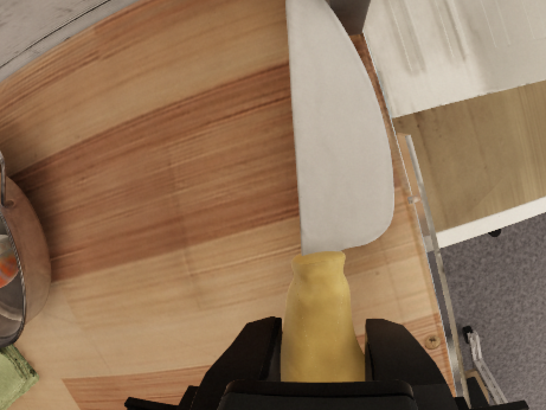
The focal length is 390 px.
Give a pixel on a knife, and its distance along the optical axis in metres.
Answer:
(323, 66), 0.102 metres

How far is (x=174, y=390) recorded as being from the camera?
0.619 feet

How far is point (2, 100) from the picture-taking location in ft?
0.564

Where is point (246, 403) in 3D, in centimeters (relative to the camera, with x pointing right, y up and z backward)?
(-0.4, -2.7, -4.8)

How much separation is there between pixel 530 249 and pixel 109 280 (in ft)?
2.730

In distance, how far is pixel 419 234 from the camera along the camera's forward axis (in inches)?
5.94

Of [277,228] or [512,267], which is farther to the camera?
[512,267]

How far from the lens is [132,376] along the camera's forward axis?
19.2 centimetres

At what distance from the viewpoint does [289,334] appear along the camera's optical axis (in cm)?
10.6

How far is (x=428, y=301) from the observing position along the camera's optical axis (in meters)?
0.156

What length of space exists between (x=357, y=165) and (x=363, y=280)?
0.070 m

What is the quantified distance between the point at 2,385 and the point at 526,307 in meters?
0.942

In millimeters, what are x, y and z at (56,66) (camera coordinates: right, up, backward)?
(-109, 64, -163)

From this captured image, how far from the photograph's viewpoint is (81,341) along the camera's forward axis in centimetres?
19.3

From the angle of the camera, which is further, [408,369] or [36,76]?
[36,76]

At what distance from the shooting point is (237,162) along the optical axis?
0.515 feet

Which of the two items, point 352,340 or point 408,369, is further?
point 352,340

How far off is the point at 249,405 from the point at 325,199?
0.068m
